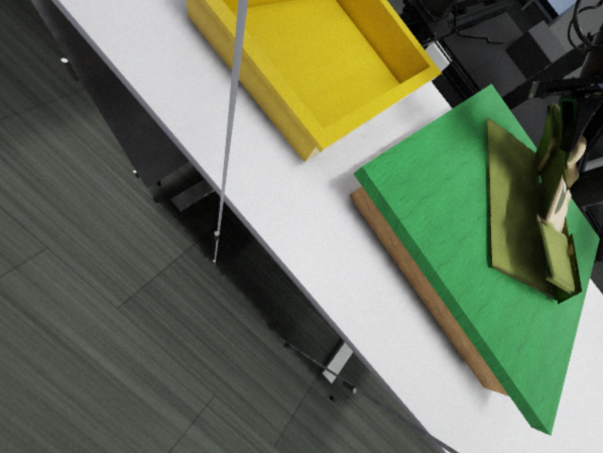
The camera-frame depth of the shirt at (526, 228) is 36.7 centimetres.
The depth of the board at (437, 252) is 28.9 centimetres.
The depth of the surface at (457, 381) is 33.9 centimetres.
